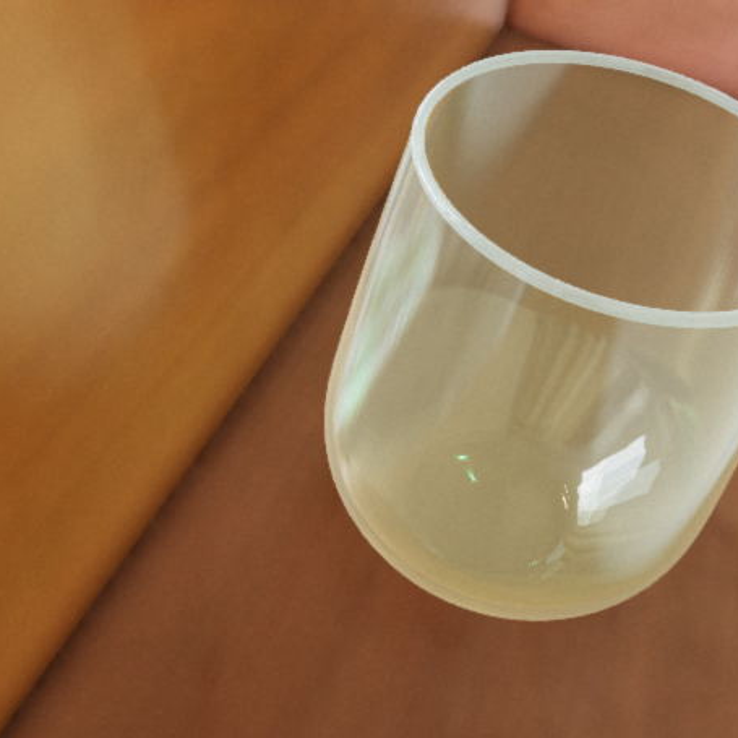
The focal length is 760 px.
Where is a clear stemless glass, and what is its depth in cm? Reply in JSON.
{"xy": [597, 437], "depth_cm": 11.5}
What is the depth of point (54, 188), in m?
0.112
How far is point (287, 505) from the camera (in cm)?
20.0
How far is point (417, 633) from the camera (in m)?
0.183
